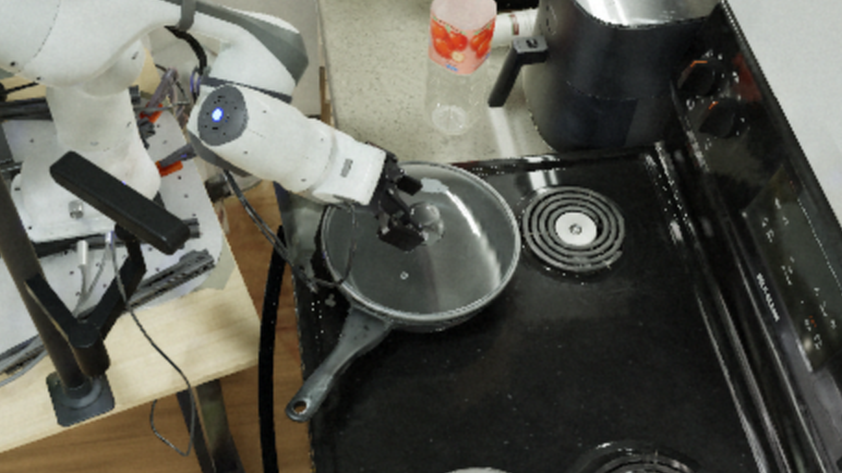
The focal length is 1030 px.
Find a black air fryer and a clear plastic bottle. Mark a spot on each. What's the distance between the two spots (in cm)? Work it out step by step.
Black air fryer: at (586, 128), depth ≈ 154.9 cm
Clear plastic bottle: at (453, 93), depth ≈ 156.2 cm
Offset in the image plane ≈ 20.7 cm
Depth offset = 156.2 − 154.9 = 1.3 cm
Straight-line distance = √(offset in the image plane² + depth offset²) = √(20.7² + 1.3²) = 20.7 cm
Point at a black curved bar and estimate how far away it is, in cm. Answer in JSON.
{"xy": [264, 374], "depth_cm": 140.9}
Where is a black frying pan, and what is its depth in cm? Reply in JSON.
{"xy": [353, 344], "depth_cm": 127.7}
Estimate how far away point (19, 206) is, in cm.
155.9
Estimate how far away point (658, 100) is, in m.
1.51
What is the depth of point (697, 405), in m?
1.33
